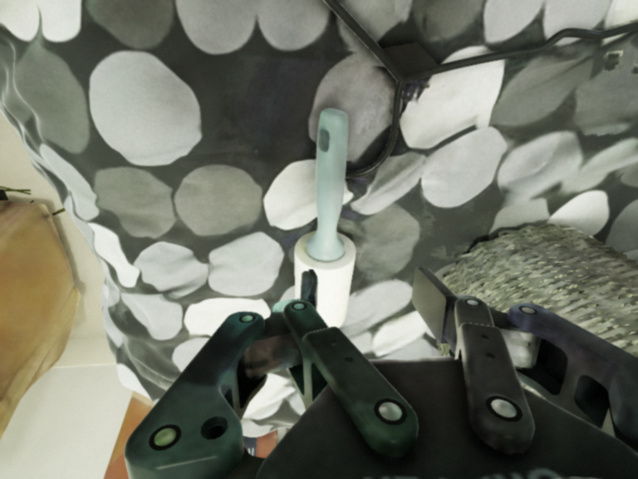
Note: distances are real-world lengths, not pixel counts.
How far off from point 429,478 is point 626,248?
495mm

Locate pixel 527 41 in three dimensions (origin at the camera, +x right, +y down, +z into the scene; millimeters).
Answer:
(157, -149, 238)

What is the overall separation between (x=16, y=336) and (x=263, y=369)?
125.8cm

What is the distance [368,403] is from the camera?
7.0 cm

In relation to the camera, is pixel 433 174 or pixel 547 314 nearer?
pixel 547 314

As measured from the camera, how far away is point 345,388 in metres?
0.075

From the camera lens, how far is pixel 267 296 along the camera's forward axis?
0.367m

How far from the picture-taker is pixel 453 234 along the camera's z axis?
1.153 ft

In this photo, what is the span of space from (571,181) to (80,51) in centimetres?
43.2

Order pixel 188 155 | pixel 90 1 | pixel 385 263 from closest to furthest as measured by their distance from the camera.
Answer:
pixel 90 1
pixel 188 155
pixel 385 263

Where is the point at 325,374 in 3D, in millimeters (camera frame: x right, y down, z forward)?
(2, 36, 84)

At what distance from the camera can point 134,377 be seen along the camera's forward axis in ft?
1.806

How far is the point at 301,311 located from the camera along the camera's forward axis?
0.116 m

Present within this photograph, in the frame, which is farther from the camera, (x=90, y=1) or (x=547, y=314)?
(x=90, y=1)

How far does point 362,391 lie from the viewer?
0.241 ft

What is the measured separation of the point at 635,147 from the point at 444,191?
174mm

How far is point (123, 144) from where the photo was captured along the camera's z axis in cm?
25.4

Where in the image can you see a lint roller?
(332, 282)
